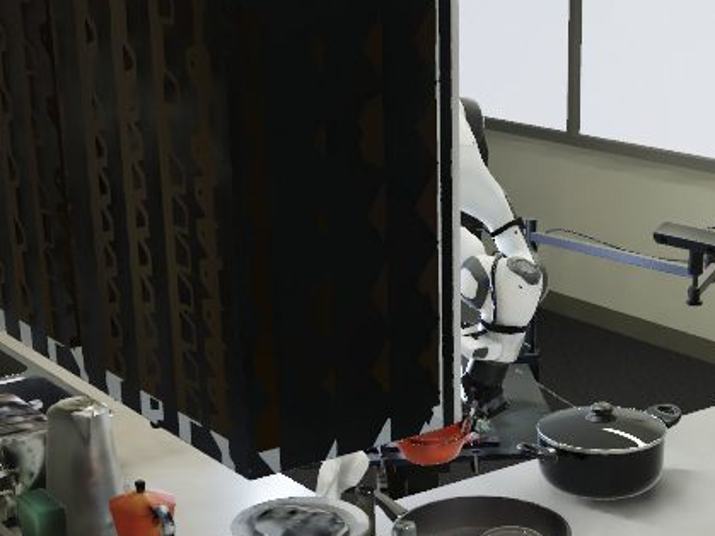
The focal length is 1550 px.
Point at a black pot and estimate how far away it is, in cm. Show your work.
Position in the image: (621, 471)
Opposite edges: (539, 466), (662, 469)
Apparent span = sqrt((662 - 539)**2 + (469 - 466)**2) = 123 px
Actual span ~ 23.4 cm
Depth = focal length * actual span / apparent span = 1550 * 23.4 / 123 = 294.9 cm
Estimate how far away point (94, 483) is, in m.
2.804
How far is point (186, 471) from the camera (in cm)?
319.9
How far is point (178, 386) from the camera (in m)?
1.996
